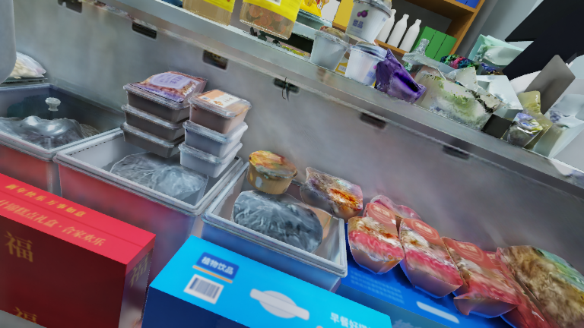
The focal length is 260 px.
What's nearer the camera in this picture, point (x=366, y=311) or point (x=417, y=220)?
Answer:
Point (x=366, y=311).
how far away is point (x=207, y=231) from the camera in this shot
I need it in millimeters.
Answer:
Approximately 498 mm.
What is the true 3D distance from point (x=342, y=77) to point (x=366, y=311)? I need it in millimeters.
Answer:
Approximately 501 mm.
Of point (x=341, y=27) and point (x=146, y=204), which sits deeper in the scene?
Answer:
Point (x=341, y=27).
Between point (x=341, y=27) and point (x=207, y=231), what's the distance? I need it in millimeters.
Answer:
Approximately 1567 mm.
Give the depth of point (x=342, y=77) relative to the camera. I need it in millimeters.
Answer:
Approximately 621 mm.
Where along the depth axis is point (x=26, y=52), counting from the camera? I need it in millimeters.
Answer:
Approximately 723 mm.
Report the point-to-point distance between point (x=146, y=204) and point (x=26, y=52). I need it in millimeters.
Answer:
Approximately 643 mm.
